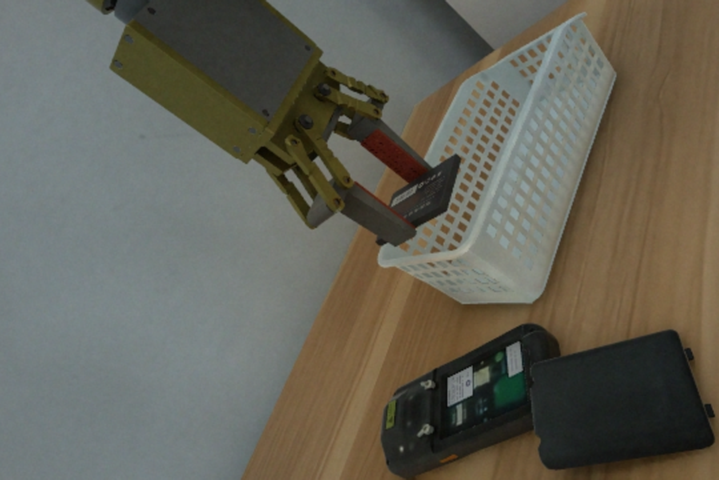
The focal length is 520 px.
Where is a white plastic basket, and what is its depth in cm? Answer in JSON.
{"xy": [554, 127], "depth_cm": 41.6}
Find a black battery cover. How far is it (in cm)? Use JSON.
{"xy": [575, 412], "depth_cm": 28.7}
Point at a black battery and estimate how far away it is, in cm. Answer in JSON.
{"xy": [426, 207], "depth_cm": 35.8}
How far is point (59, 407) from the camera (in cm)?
53.3
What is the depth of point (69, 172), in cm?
58.4
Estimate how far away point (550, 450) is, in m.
0.282
